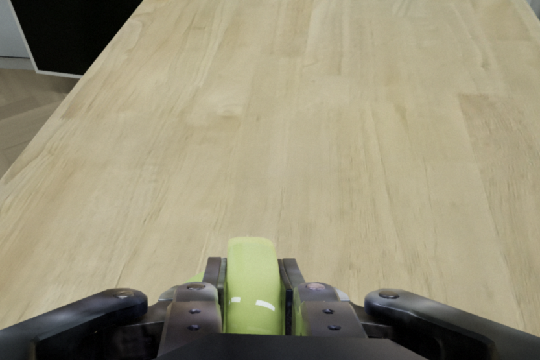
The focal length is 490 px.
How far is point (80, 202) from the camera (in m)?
0.39
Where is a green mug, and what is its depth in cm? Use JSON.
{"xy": [258, 264], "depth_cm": 15.7}
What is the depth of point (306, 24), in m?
0.61
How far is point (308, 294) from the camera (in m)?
0.13
